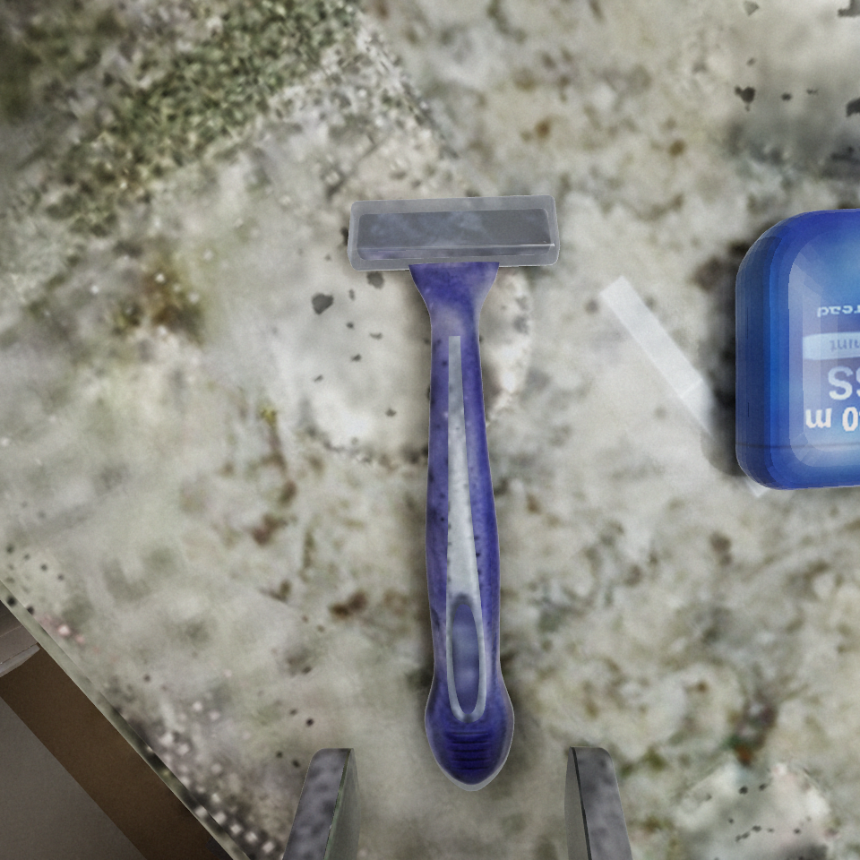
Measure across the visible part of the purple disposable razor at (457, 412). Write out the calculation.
Actual size ≈ 12.4 cm
Endpoints: (451, 198), (470, 790)
Apparent size = sqrt((470 - 451)^2 + (790 - 198)^2) = 592 px
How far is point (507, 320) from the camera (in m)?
0.12
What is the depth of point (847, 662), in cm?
12.0
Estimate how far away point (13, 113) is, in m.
0.11
